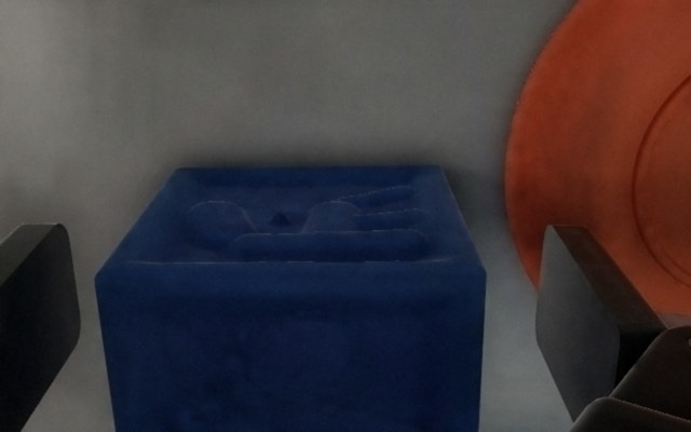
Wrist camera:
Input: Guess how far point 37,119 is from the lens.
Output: 15.1 centimeters
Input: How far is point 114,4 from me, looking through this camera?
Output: 14.3 centimeters
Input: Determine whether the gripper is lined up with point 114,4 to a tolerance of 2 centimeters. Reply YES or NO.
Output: NO
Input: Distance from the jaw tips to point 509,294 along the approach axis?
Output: 1.9 centimeters
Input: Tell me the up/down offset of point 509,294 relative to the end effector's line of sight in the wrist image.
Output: down: 1.9 centimeters
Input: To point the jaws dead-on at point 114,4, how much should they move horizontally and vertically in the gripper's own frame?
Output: left: 3.6 centimeters; up: 4.1 centimeters
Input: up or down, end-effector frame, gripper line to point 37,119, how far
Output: up: 1.9 centimeters
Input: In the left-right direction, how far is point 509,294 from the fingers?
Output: right: 4.2 centimeters
